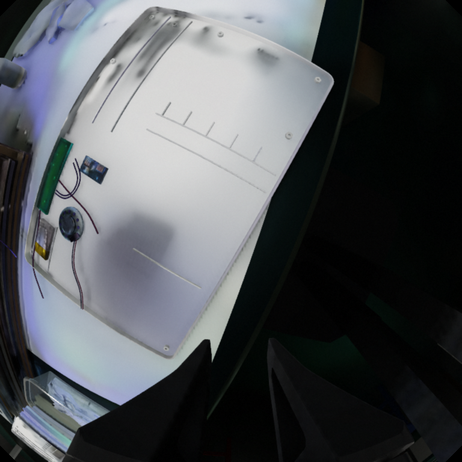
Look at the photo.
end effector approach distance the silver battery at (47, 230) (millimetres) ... 62
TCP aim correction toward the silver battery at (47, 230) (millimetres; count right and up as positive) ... [-172, 43]
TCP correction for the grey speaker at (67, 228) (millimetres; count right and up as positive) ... [-143, 45]
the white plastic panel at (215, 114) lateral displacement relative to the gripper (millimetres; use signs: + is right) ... -16
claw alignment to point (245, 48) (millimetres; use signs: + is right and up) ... [6, 189]
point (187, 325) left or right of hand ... left
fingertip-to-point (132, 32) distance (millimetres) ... 260
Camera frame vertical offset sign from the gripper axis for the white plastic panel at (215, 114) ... up
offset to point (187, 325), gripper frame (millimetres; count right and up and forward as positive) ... [-41, -36, 60]
